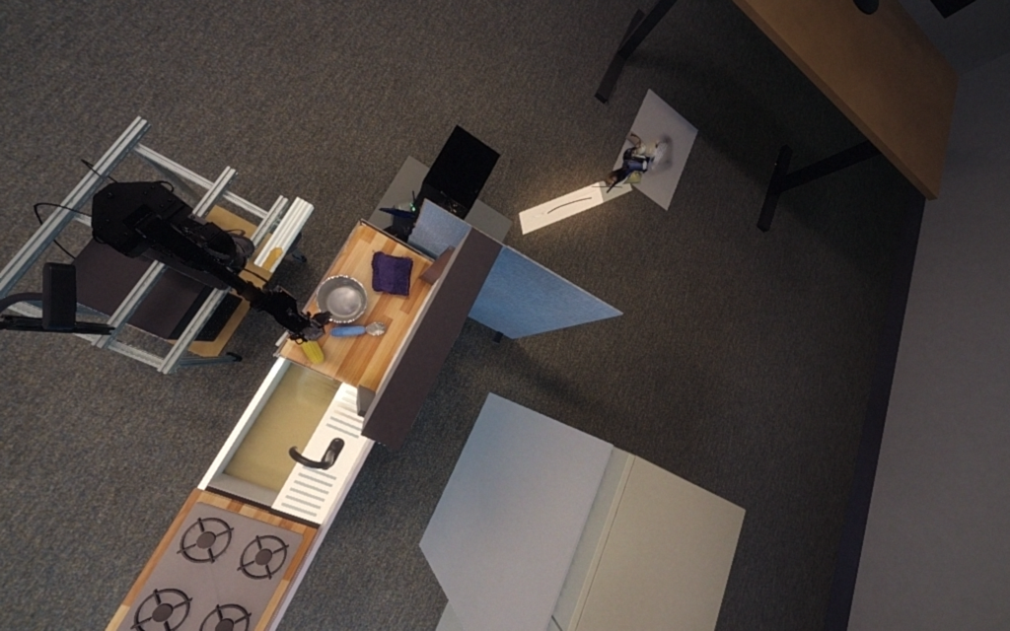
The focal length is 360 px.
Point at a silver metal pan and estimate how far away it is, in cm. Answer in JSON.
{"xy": [328, 295], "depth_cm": 91.1}
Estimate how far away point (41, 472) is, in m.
1.083
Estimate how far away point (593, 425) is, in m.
1.725
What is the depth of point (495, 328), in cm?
155.8
